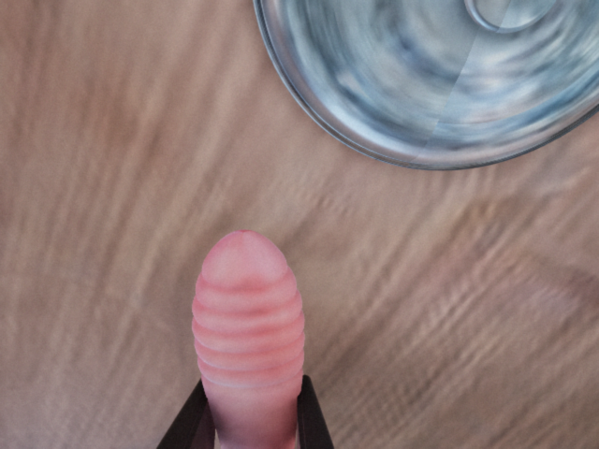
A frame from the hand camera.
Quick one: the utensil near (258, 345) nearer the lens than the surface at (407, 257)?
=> Yes.
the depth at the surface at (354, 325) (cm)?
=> 16.0 centimetres.
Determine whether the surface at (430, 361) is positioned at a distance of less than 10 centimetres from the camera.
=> No.
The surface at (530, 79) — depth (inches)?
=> 4.1 inches.
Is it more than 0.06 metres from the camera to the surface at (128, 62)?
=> Yes.
